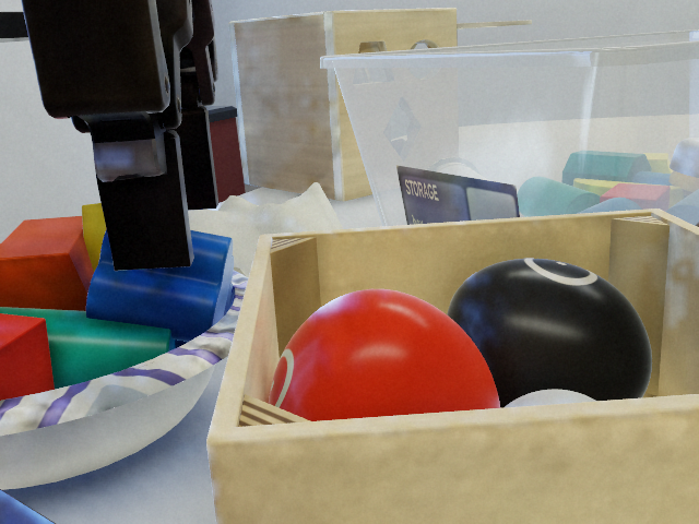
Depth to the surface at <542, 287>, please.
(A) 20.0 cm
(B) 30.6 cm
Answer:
(A)
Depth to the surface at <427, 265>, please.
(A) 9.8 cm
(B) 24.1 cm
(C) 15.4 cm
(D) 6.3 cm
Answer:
(B)
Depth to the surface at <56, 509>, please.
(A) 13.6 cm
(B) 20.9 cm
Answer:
(B)
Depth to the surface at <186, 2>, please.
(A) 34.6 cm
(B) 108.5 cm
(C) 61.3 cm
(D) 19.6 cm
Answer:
(D)
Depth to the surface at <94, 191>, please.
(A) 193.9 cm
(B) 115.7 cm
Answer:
(A)
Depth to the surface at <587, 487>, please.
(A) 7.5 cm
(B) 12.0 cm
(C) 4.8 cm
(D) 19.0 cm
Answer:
(B)
